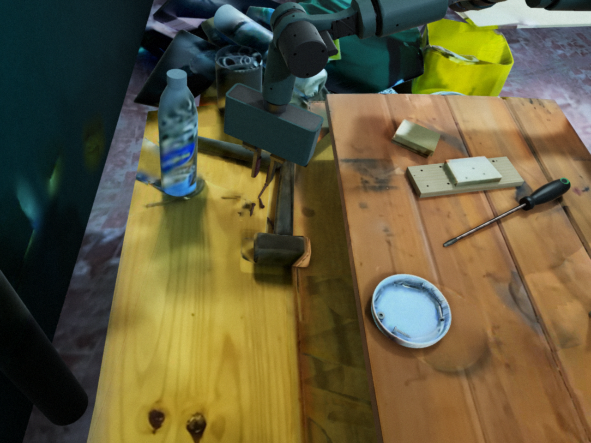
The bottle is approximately 63 mm in width.
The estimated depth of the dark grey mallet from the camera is 772 mm.
